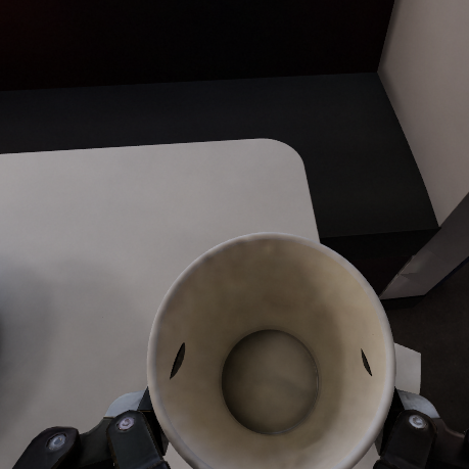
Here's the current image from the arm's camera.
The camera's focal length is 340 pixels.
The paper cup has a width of 8.8 cm.
